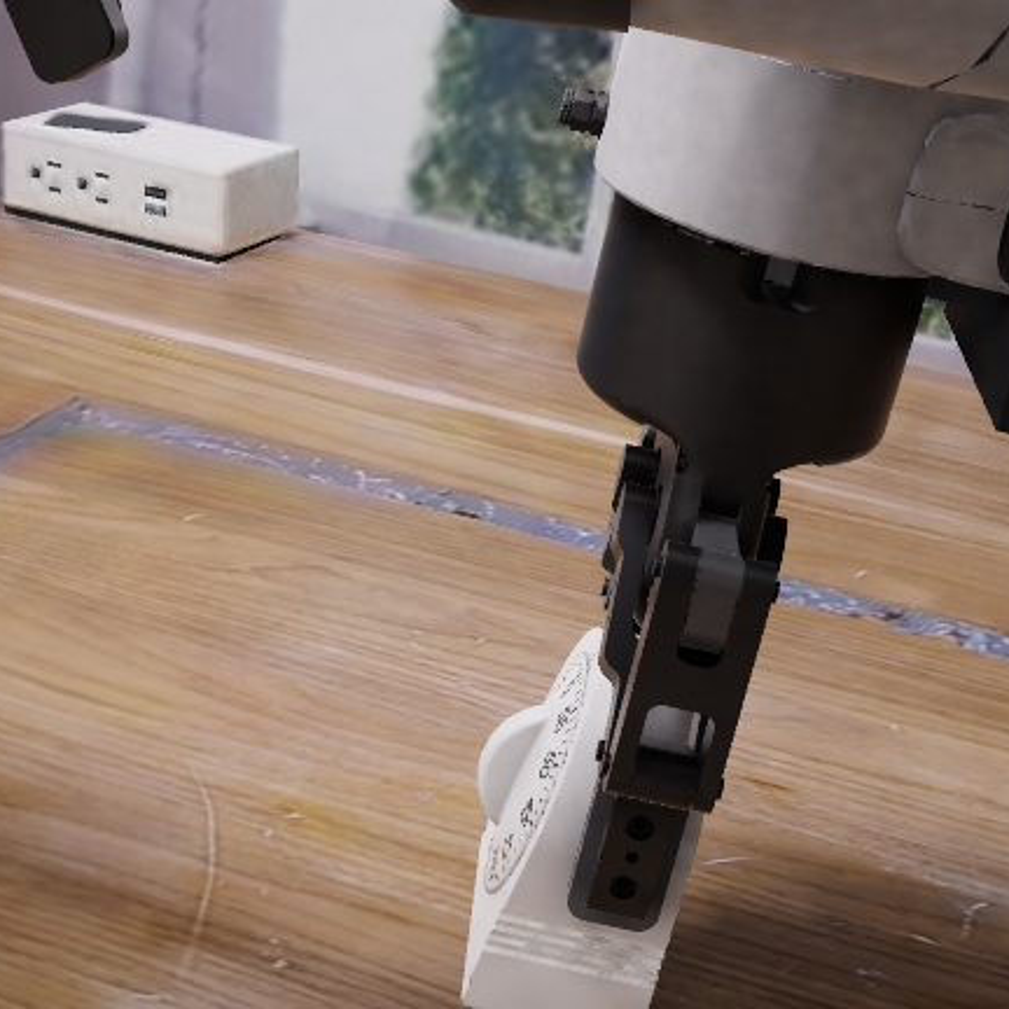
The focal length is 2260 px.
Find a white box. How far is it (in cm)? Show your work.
Position in the image: (164, 204)
Opposite edges: (0, 150), (298, 214)
Apparent size = sqrt((298 - 0)**2 + (214 - 150)**2) = 305 px
True size ~ 15.6 cm
Distance from the camera = focal length * true size / apparent size = 2260 * 15.6 / 305 = 115.6 cm
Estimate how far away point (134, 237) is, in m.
1.151
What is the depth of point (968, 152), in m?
0.474
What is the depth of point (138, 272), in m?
1.114
